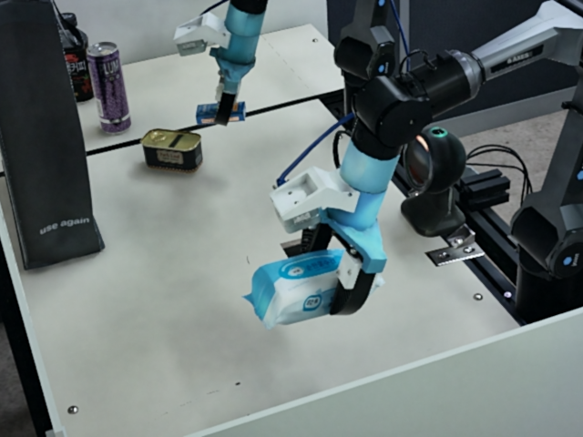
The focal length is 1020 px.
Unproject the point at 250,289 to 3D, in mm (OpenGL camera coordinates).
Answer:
(-59, -101, -1443)

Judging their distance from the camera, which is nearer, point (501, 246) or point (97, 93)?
point (501, 246)

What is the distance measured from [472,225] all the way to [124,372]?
0.583 m

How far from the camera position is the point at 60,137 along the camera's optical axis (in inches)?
56.03

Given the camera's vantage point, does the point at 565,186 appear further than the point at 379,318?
No

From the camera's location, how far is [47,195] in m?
1.475

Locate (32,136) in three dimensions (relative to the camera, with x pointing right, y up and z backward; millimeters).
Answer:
(-361, 115, -1420)

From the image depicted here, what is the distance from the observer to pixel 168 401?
127.1cm

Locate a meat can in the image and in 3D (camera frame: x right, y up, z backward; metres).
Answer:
(187, 153), at (-0.171, 0.107, -1.676)

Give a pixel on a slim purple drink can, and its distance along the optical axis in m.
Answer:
(118,117), 1.810 m

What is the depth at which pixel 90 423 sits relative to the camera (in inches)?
49.17

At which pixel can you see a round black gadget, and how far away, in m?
[437, 149], 1.452 m

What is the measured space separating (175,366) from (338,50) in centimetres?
68.6

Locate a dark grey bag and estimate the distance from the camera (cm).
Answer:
(33, 96), 139.2 cm

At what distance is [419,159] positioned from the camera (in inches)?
58.64

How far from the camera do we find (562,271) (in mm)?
1279

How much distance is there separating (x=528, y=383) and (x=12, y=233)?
3.364 ft

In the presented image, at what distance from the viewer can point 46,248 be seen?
1.501 meters

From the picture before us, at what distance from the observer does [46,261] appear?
151.2 cm

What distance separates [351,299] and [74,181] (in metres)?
0.511

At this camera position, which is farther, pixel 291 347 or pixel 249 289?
pixel 249 289
